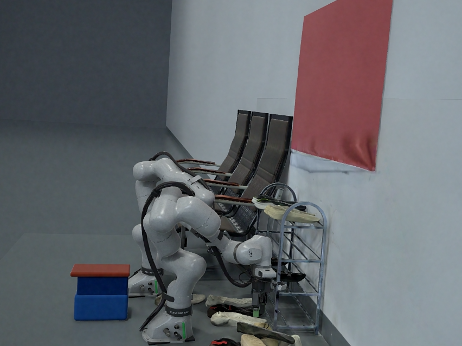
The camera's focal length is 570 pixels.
With the gripper opened to 0.13 m, will the blue box at (103, 286) fit between the fingers?
=> No.
How far into the scene is the metal shoe rack at (288, 291), counting from the camera?
=> 2.64 m.
Length of the straight line joining the beige shoe at (300, 216) and the blue box at (103, 286)?
=> 0.96 m.
